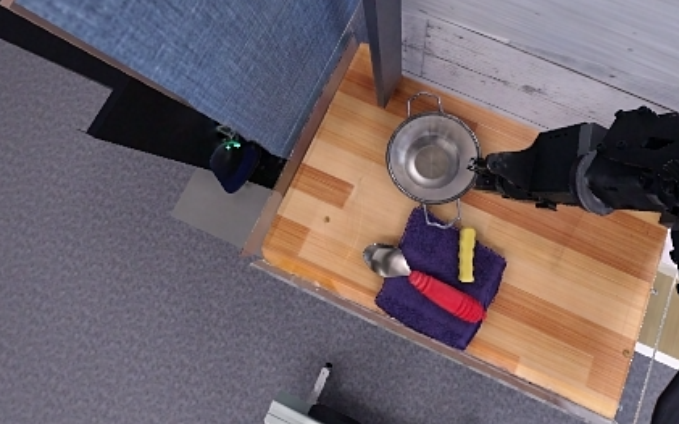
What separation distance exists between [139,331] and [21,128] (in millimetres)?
741

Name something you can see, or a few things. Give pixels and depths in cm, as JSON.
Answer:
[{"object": "silver metal container", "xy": [433, 153], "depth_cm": 32.2}, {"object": "spoon", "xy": [379, 260], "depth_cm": 32.0}, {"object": "yellow wavy stick", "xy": [466, 258], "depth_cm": 29.1}, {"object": "purple cloth", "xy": [433, 258], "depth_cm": 31.0}]

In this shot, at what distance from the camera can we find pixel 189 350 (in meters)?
1.044

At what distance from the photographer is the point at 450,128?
30.4 cm

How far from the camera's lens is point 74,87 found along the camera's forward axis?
3.845ft

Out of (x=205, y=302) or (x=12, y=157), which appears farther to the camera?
(x=12, y=157)

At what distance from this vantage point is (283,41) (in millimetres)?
262

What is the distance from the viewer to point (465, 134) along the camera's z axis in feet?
0.964

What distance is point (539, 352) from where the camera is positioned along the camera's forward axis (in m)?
0.293

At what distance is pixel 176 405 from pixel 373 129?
1.025 m

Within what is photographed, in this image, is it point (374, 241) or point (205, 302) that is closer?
point (374, 241)

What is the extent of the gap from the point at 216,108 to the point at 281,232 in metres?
0.156

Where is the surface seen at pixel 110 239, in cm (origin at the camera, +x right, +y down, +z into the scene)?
(-62.5, 5.7, 111.5)

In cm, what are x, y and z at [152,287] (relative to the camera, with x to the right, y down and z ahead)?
(-49.1, 19.6, 107.8)

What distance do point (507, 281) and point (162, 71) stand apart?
0.331 m

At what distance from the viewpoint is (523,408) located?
2.695ft

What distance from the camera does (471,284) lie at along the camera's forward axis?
29.5 cm

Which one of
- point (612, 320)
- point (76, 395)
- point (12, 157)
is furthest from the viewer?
point (12, 157)
